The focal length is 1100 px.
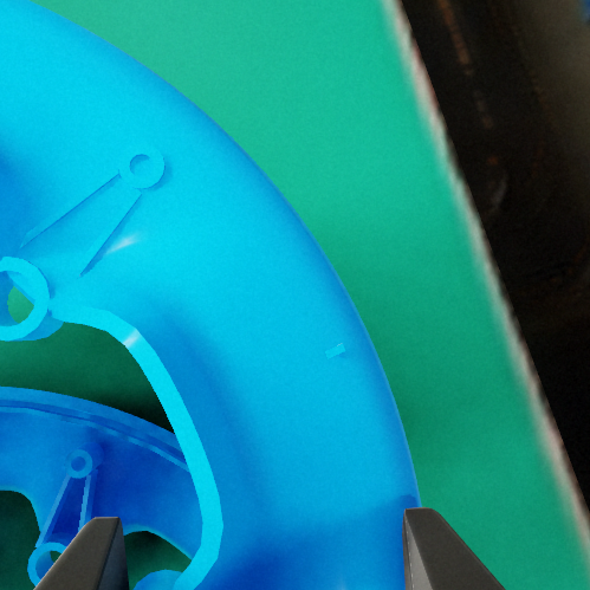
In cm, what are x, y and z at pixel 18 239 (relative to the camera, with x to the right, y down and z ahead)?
(-2.7, -0.5, 10.5)

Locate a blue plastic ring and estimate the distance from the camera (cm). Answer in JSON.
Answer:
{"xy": [151, 261], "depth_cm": 10.7}

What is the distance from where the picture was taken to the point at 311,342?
0.109 m

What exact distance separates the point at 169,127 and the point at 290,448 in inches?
1.35

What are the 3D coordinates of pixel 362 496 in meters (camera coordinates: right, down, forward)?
(0.007, 0.019, 0.109)

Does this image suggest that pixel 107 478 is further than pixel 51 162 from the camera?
Yes

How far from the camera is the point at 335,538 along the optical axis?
4.24 inches

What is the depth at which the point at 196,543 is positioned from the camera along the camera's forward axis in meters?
0.196

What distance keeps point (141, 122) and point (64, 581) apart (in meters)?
0.044

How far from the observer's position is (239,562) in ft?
0.339

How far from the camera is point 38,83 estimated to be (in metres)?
0.108

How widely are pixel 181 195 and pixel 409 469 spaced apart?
0.036 m

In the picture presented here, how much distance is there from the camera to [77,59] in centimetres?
11.1

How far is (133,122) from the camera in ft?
0.360

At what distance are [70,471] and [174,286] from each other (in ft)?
0.274

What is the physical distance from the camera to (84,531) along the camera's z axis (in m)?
0.104

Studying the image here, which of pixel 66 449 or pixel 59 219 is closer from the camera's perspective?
pixel 59 219
